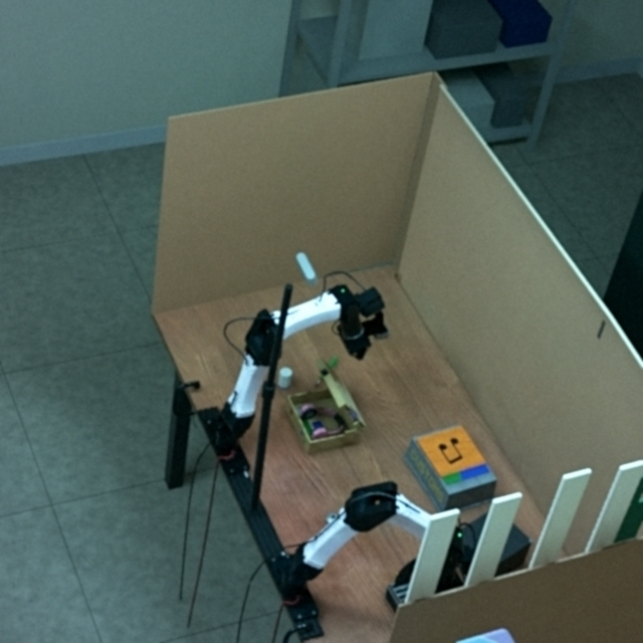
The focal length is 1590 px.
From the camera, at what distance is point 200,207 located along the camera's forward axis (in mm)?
4531

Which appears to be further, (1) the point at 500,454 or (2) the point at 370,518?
(1) the point at 500,454

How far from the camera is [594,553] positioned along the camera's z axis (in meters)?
3.400

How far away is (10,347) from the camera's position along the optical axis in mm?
5590

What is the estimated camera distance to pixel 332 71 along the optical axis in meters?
6.025

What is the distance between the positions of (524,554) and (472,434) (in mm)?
477

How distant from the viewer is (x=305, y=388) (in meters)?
4.632

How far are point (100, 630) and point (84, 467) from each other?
2.095ft

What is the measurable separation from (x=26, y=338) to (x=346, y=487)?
171.6 cm

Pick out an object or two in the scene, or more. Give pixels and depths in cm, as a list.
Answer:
- paint box [331,395]: 459.3 cm
- flat panel [472,471]: 437.2 cm

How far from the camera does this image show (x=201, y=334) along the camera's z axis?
4.731m

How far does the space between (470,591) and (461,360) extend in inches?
58.30

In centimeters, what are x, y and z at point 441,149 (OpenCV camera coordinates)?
(34.5, -49.5, 457.4)

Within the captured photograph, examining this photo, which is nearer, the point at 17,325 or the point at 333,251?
the point at 333,251

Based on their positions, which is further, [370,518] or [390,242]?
[390,242]

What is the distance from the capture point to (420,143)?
472.8 cm

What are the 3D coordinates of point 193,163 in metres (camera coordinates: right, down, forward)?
(-0.354, -0.437, 4.398)

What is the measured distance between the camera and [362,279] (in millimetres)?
4994
